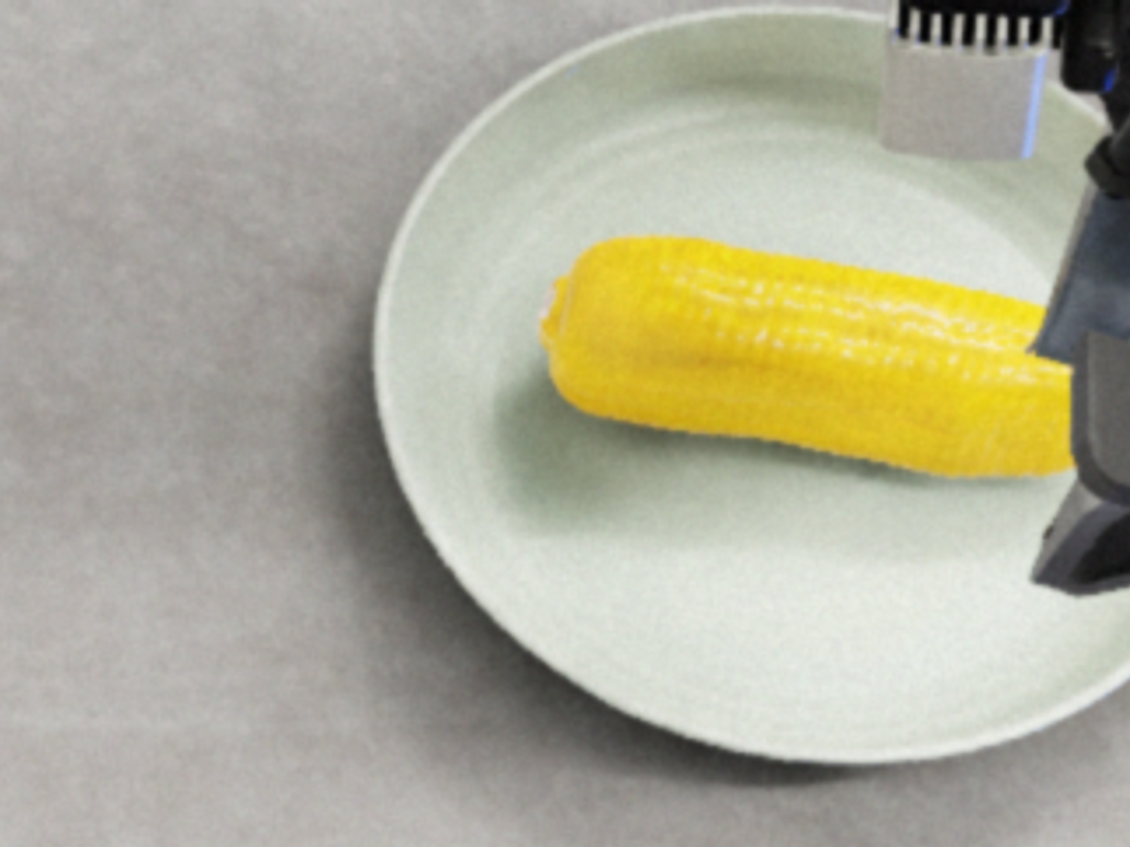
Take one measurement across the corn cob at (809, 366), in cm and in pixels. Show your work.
Real size ≈ 4.0 cm
Opposite edges: (796, 444), (827, 262)
Size in the image = √((827 − 796)² + (444 − 262)²) = 185 px
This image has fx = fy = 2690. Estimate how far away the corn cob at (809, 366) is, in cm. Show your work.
Distance = focal length × real size ÷ size in the image = 2690 × 4.0 ÷ 185 = 58.2 cm
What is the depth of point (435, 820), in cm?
56.3
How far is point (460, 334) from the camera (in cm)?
60.8
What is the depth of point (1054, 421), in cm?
58.2
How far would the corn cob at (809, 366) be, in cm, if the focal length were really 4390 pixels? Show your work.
Distance = focal length × real size ÷ size in the image = 4390 × 4.0 ÷ 185 = 94.9 cm
